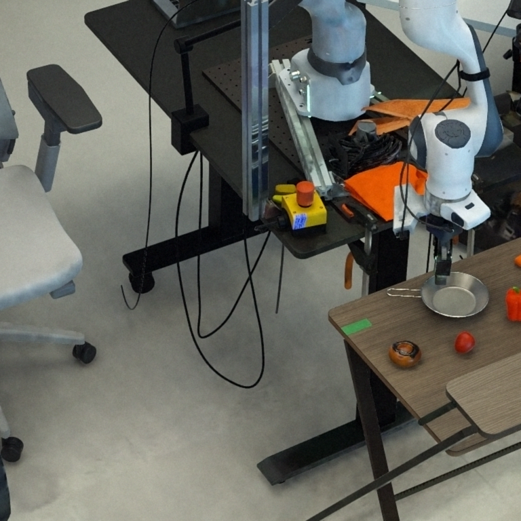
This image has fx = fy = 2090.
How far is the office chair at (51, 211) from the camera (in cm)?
476.6
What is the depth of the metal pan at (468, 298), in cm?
416.0
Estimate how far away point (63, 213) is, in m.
5.488
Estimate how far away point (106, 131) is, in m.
5.746
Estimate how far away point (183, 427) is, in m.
4.903
